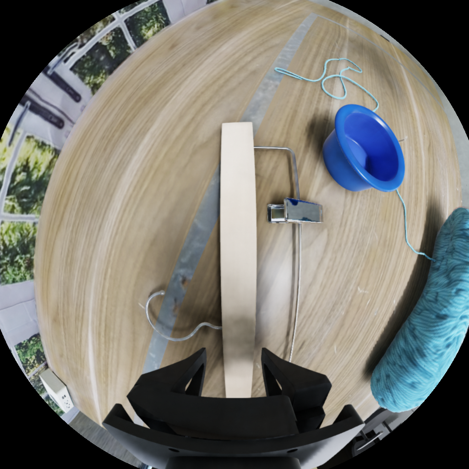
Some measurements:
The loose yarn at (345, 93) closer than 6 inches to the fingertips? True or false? False
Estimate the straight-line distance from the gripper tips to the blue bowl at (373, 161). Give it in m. 0.231 meters
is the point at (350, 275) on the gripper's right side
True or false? True
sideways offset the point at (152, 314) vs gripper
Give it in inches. 3.2 inches left
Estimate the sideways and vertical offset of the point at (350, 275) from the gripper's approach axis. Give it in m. 0.115 meters right, then 0.061 meters up
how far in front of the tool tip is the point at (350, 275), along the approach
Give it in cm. 1.8 centimeters
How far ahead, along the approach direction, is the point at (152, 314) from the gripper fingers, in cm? 2.2 centimeters
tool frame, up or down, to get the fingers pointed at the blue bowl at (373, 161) Up
